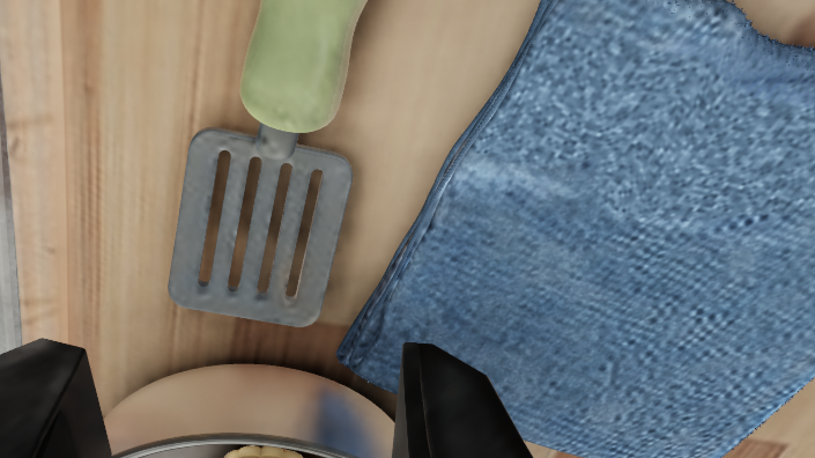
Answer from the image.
Exercise: find the lateral displacement from the fingertips to the blue folded cloth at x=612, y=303.
Options: 3 inches left | 3 inches right
3 inches right
Which do the jaws come closer to, the spot at x=378, y=377 or the slotted spatula?
Options: the spot at x=378, y=377 | the slotted spatula
the slotted spatula
Based on this wrist cam shot, is the spot at x=370, y=431 left of where the TCP is now?
Options: No | Yes
No
Estimate how much forward motion is left before the fingertips come level with the blue folded cloth. Round it.
2 inches
tcp to the spot at x=370, y=431 along the approach axis, how far
Options: 6 inches | 2 inches | 1 inch | 3 inches
2 inches
